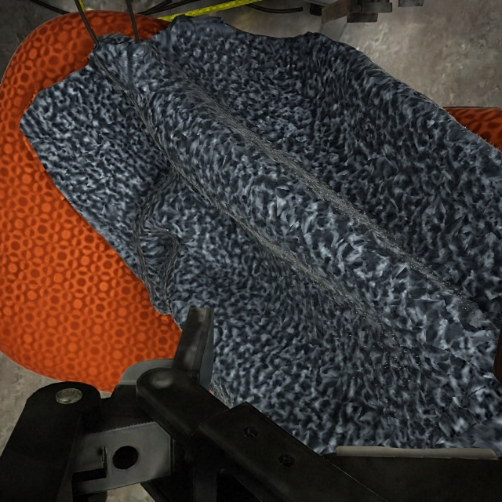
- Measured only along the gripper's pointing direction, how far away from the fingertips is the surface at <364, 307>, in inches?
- The approach depth from the fingertips to the surface at <364, 307> is about 7.8 in.
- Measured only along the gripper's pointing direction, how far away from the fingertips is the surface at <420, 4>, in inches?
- The approach depth from the fingertips to the surface at <420, 4> is about 11.5 in.
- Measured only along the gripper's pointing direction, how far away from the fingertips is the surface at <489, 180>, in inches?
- The approach depth from the fingertips to the surface at <489, 180> is about 7.9 in.
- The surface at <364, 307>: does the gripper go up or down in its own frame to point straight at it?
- To aim directly at the surface at <364, 307>, the end effector must shift, in its own frame, down.
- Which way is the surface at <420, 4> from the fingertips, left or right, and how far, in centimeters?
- Measured sideways from the fingers, the position of the surface at <420, 4> is 9.7 cm to the right.
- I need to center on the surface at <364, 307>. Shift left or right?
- From the hand's current position, the surface at <364, 307> is to the right.
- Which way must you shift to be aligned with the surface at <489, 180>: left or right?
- In the photo, the surface at <489, 180> is found to the right of the gripper.
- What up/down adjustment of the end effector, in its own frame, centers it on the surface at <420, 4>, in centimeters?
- In the end effector's frame, the vertical correction needed to align with the surface at <420, 4> is 12.8 cm up.
